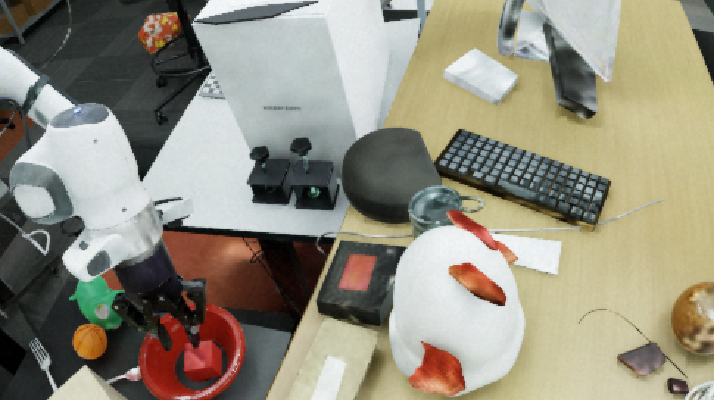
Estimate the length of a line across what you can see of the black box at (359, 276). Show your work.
True size ≈ 12.4 cm
Opposite edges: (348, 320), (369, 242)
Size in pixels = √((369 − 348)² + (320 − 242)²) = 81 px
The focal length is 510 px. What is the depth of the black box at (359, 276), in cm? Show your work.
Distance from the camera = focal length × true size / size in pixels = 510 × 12.4 / 81 = 78.1 cm
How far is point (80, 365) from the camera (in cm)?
80.1
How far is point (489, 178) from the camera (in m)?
0.875
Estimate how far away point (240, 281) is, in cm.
177.7
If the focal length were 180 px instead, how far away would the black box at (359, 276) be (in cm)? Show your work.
Distance from the camera = focal length × true size / size in pixels = 180 × 12.4 / 81 = 27.6 cm
